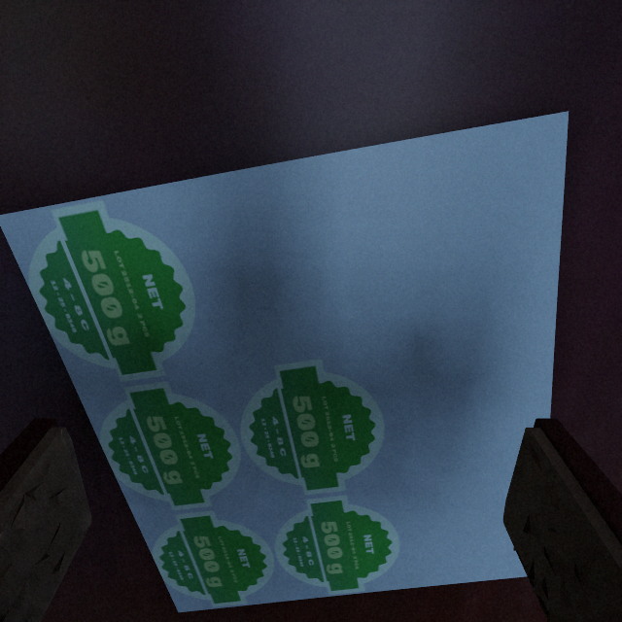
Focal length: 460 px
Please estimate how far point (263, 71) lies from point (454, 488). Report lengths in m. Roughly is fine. 0.15 m
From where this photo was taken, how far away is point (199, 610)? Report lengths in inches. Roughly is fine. 8 in
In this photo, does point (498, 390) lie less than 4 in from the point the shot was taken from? No
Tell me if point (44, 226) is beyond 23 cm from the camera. No
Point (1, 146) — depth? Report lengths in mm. 124 mm
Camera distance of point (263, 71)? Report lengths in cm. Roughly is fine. 12 cm
